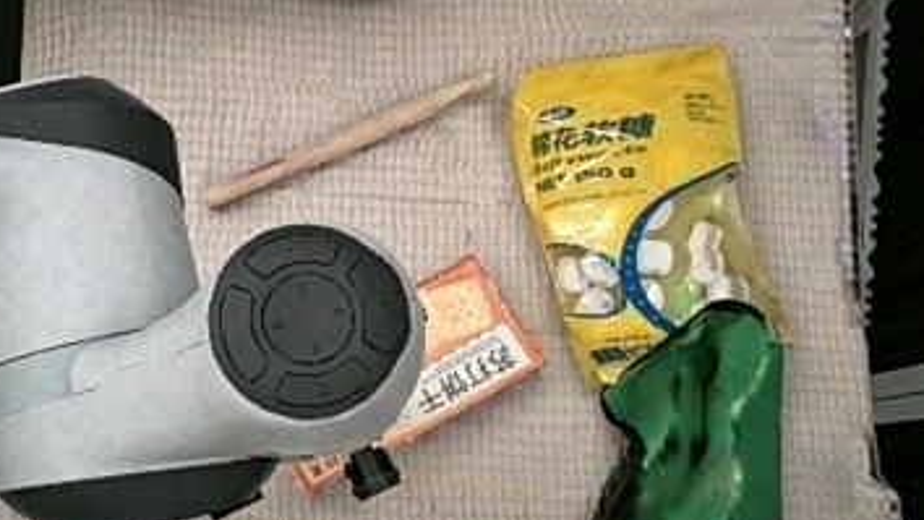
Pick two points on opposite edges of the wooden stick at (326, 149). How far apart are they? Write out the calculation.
Real size: about 23.6 cm
Edge pixels: (206, 202), (493, 76)
Size in the image = sqrt((493 - 206)^2 + (202 - 76)^2) = 313 px
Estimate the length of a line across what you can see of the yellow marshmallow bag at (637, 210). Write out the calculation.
Real size: about 15.5 cm
Edge pixels: (535, 235), (743, 185)
Size in the image = sqrt((743 - 535)^2 + (235 - 185)^2) = 214 px
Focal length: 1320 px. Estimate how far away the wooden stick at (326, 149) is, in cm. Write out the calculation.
Distance = focal length * real size / size in the image = 1320 * 23.6 / 313 = 99.5 cm
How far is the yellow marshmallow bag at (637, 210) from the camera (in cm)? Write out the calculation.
Distance = focal length * real size / size in the image = 1320 * 15.5 / 214 = 95.6 cm
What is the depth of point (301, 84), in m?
1.010
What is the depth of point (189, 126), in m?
1.003
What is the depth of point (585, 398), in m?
0.976
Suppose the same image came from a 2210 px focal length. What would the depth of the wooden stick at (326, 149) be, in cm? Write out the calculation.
Distance = focal length * real size / size in the image = 2210 * 23.6 / 313 = 166.6 cm
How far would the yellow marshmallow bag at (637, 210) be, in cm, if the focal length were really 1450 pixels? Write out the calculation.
Distance = focal length * real size / size in the image = 1450 * 15.5 / 214 = 105.0 cm
